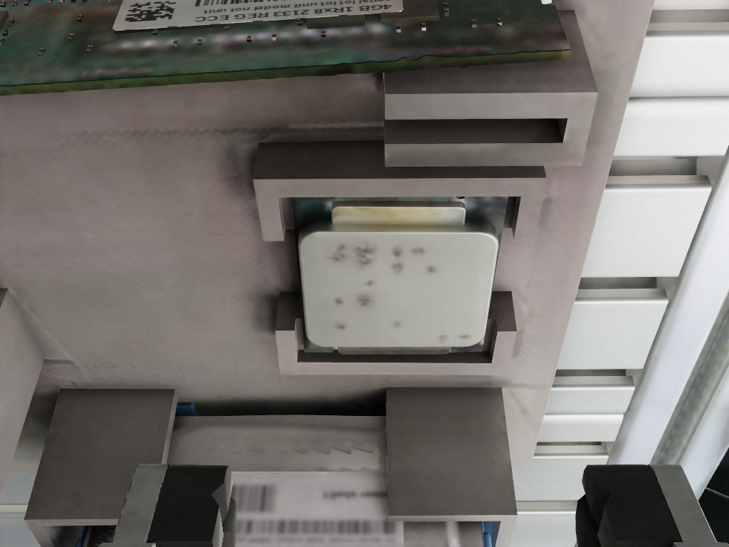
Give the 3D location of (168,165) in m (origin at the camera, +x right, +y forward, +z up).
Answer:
(-0.043, 0.177, 0.023)

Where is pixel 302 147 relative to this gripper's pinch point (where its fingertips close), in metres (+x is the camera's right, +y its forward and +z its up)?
(-0.020, 0.034, 0.062)

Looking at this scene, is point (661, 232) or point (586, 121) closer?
point (586, 121)

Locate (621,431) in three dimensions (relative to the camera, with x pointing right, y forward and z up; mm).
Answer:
(84, 267, -52)

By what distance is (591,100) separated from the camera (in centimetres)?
13.5

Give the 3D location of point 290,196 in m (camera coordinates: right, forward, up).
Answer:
(-0.015, 0.167, 0.016)

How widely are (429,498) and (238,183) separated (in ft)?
0.315

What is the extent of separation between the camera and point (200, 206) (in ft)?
0.609

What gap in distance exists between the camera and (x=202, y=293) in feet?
0.679

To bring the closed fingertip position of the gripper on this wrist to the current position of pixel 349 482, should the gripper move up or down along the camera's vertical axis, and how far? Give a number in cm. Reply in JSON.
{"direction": "down", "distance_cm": 2.1}

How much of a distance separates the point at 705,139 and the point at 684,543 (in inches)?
3.91

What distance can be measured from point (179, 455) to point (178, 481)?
0.105 metres

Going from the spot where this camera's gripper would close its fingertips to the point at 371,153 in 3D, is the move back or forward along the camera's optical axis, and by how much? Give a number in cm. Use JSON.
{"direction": "forward", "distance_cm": 3.2}

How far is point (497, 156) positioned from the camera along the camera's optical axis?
14.3 cm

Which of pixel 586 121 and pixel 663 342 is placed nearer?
pixel 586 121

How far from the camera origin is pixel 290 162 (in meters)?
0.167

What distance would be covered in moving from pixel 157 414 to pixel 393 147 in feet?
0.411

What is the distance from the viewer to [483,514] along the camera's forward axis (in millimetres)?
209

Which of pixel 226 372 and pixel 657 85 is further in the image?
pixel 226 372

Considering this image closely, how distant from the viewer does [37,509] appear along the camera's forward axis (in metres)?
0.211

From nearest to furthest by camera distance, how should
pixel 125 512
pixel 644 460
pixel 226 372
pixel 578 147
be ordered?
1. pixel 125 512
2. pixel 578 147
3. pixel 226 372
4. pixel 644 460

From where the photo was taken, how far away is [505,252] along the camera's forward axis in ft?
0.644

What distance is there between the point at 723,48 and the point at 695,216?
0.047 m

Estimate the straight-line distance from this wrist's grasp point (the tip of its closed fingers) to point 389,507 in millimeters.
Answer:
78

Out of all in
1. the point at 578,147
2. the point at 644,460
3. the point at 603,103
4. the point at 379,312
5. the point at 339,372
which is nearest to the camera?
the point at 578,147

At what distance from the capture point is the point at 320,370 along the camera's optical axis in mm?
209
